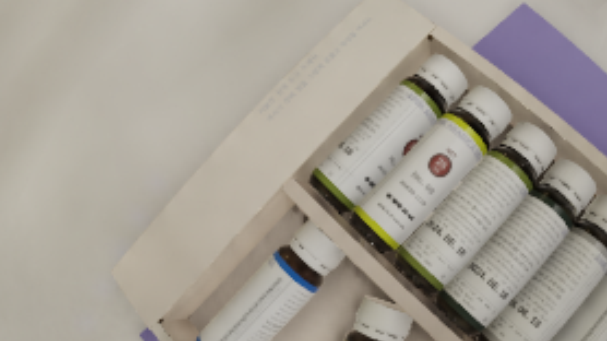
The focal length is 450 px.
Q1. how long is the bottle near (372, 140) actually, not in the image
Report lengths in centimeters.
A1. ~6.3 centimetres.

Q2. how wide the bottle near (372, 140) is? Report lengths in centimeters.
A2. ~2.2 centimetres.

